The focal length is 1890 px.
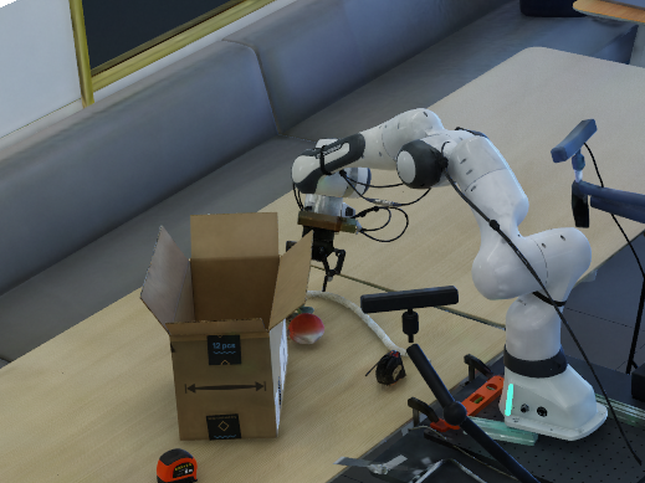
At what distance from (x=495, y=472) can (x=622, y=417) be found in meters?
0.309

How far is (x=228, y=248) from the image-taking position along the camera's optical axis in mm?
4181

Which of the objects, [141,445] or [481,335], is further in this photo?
[481,335]

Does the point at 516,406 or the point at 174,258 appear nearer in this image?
the point at 516,406

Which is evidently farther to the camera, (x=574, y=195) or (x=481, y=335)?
(x=481, y=335)

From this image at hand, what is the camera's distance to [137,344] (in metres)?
4.396

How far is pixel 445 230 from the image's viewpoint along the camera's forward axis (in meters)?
4.818

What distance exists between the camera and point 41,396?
165.82 inches

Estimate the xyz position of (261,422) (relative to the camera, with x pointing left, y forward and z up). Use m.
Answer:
(0.128, 3.984, -0.383)

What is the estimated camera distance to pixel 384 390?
4152mm

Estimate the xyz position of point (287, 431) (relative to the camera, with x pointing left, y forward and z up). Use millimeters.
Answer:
(74, 4027, -405)

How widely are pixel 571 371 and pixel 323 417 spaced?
1.831 feet

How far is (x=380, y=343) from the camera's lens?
4.336 metres

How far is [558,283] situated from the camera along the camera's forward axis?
375.7cm

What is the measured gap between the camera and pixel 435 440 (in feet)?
12.814

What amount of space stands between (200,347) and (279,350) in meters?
0.233

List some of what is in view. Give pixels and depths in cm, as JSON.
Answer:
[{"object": "cardboard box", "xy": [247, 306], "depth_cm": 423.2}, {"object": "white rope", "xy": [390, 343], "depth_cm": 430.0}]

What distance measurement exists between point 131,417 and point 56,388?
0.230m
